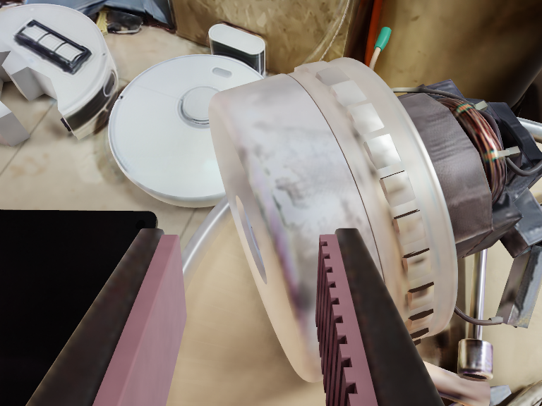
The left-right offset of the point at (283,312) with respect to the end effector is 1 cm right.
In camera coordinates, the point at (283,312) has a depth of 21 cm.
The gap between the jaw tips and the point at (266,201) is about 8 cm.
